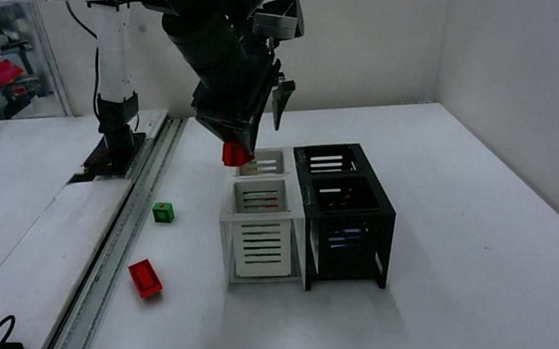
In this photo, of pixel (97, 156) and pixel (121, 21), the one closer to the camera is pixel (121, 21).
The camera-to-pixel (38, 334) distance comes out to 480 millimetres.
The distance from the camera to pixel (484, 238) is 641 millimetres.
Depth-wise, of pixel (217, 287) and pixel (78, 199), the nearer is pixel (217, 287).
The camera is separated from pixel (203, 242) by 638 millimetres.
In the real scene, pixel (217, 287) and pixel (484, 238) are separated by 419 millimetres, point to point.
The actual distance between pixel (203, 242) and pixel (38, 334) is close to 267 millimetres.
